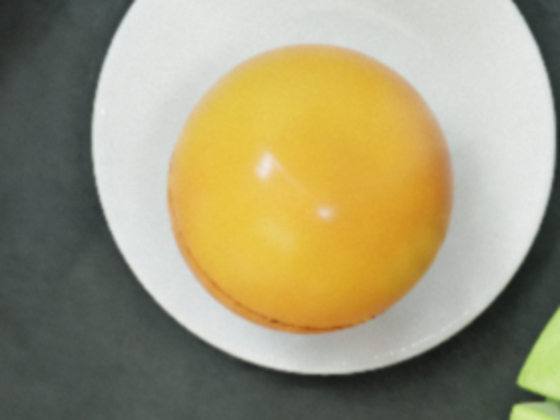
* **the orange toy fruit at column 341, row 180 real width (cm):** 5.4
